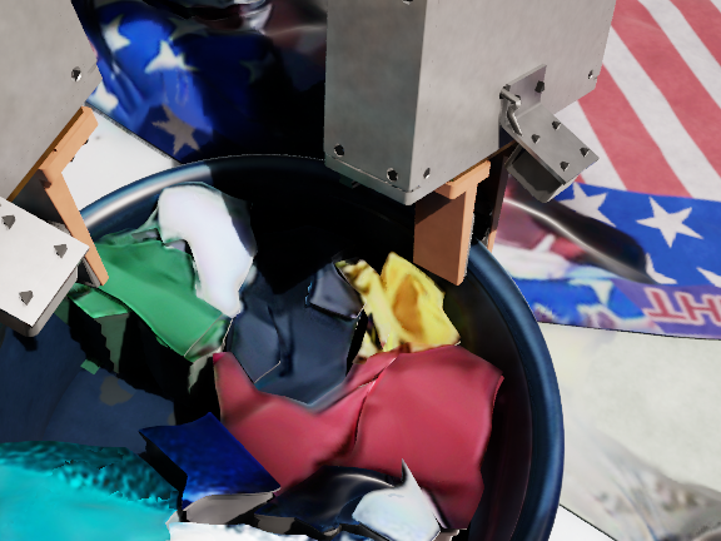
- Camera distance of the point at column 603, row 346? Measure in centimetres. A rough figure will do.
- Measured from the camera, the point at column 603, row 346 is 51 centimetres away.
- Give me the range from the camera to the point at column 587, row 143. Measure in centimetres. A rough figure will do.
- The scene depth at the point at column 587, row 143 is 58 centimetres.
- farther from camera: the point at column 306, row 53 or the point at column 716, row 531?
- Given the point at column 306, row 53 and the point at column 716, row 531, the farther one from the lens is the point at column 306, row 53.
